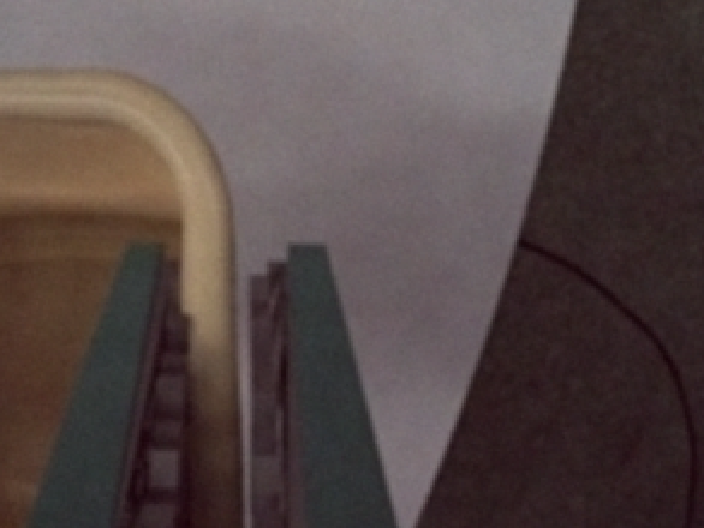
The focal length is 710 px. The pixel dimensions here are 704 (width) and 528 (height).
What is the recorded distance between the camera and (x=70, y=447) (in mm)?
49

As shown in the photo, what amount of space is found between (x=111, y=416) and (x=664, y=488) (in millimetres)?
1041

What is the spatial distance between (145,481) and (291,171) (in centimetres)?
23.7

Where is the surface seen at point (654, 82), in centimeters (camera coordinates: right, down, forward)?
(45.2, -25.1, 96.0)

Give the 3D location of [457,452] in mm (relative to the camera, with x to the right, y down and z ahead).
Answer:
(142, 248, 909)

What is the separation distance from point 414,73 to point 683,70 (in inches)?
33.64

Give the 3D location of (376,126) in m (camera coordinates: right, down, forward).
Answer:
(0.010, -0.055, 0.283)

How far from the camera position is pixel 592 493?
918 mm

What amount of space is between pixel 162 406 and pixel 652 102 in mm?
1039

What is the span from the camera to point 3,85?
6.2 centimetres

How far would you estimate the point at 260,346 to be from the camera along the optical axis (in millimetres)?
65

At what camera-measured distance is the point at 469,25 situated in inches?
11.33

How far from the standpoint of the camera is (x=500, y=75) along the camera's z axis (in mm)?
287

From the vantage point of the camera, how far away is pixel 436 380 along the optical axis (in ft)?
0.913

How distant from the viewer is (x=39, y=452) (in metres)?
0.158

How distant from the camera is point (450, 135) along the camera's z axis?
0.284m

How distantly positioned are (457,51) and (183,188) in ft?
0.801
